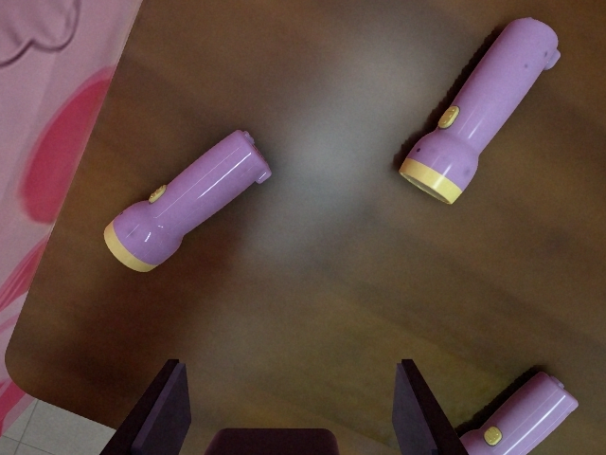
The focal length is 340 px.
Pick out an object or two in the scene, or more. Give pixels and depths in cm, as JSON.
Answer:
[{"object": "purple flashlight", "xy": [535, 404], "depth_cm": 29.2}]

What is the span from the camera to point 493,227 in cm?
27.5

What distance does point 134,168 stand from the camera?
0.257 metres

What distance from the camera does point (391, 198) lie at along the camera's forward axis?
267 millimetres

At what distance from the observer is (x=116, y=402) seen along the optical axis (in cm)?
31.9

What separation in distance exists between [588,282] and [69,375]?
46.5 cm

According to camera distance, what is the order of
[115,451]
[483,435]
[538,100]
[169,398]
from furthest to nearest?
[483,435] → [538,100] → [169,398] → [115,451]

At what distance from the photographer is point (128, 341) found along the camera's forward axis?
11.82 inches

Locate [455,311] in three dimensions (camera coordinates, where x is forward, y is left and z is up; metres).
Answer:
(0.296, -0.134, -0.073)

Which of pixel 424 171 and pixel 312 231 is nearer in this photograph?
pixel 424 171

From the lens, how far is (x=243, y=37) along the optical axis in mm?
233

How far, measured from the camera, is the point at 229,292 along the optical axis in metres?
0.288

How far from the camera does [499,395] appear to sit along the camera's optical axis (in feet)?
1.060

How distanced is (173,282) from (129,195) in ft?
0.255

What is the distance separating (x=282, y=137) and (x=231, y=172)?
5.3cm

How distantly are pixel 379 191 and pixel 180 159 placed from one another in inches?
6.04

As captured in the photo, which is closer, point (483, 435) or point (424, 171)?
point (424, 171)

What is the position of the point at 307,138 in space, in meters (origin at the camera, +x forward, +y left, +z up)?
(0.253, -0.003, 0.066)
